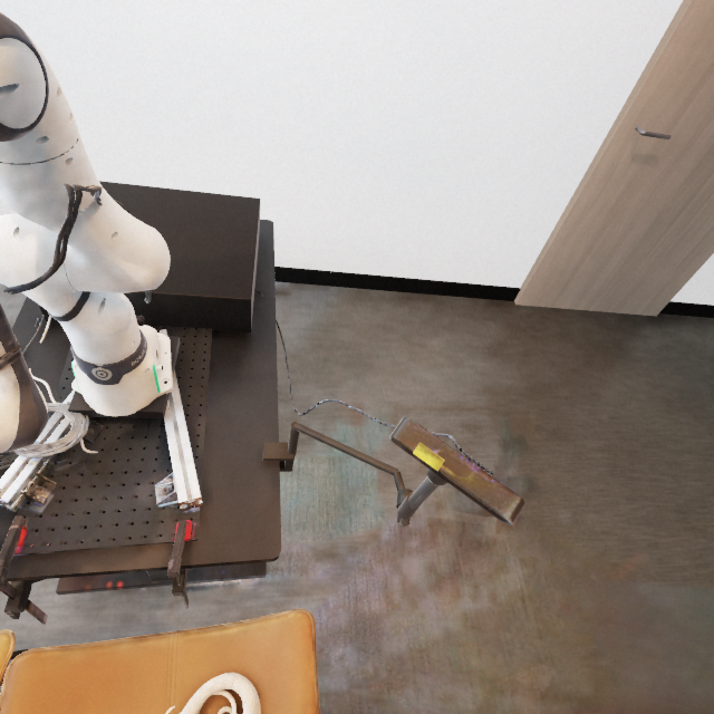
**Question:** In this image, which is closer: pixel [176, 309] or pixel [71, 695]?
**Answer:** pixel [71, 695]

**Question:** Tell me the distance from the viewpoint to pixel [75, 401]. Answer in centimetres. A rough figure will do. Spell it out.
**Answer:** ninety centimetres

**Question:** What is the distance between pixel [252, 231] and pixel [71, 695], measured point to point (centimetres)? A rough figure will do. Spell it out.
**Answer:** one hundred three centimetres

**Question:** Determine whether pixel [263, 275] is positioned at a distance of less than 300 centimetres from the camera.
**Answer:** yes

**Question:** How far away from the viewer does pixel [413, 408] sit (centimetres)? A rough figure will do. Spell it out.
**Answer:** two hundred four centimetres

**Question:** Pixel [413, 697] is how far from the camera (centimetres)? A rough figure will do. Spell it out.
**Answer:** one hundred thirty-six centimetres

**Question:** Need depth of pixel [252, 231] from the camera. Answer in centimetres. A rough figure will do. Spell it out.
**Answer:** one hundred twenty-seven centimetres

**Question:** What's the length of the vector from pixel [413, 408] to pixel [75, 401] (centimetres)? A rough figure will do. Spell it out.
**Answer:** one hundred thirty-nine centimetres

